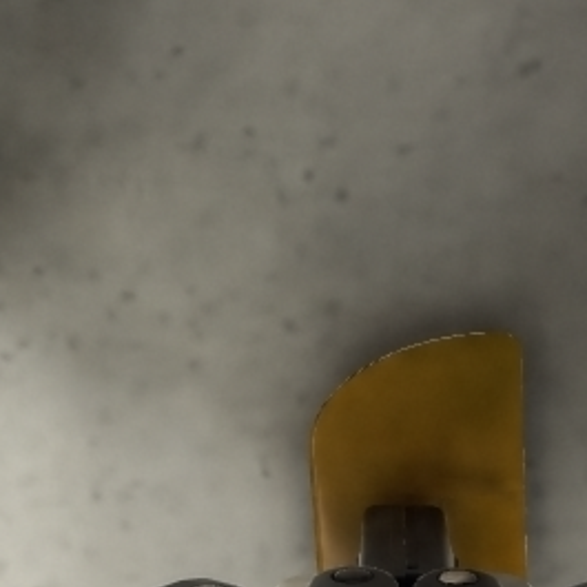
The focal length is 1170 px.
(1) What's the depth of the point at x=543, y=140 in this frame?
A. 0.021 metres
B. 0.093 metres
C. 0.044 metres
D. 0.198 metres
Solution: D.
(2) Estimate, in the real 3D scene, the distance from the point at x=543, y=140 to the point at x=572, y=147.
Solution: 0.005 metres
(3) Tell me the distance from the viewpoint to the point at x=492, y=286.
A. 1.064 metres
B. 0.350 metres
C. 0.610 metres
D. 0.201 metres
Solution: D.
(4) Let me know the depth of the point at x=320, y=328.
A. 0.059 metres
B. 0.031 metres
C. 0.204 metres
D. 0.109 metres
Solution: C.
